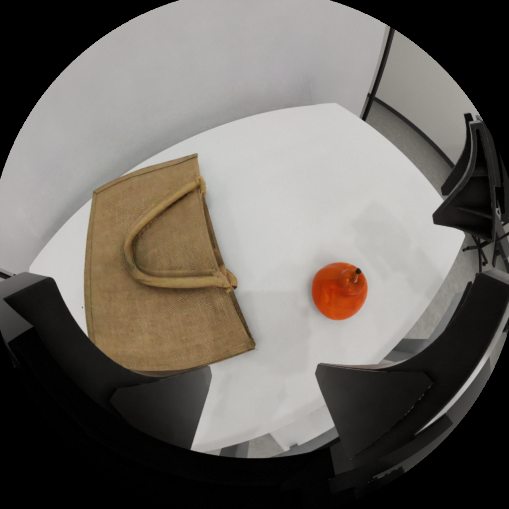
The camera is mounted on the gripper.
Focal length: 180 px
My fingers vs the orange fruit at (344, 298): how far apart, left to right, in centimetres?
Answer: right 10.2 centimetres
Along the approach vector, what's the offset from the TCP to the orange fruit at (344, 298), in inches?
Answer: 3.8 inches
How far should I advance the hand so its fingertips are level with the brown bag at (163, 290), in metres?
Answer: 0.131 metres
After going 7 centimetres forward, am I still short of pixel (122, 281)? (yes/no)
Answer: yes
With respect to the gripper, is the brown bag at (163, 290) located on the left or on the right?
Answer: left
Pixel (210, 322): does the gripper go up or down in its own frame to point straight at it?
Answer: down
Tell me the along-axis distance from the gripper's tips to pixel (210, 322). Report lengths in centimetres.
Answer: 11.2 centimetres
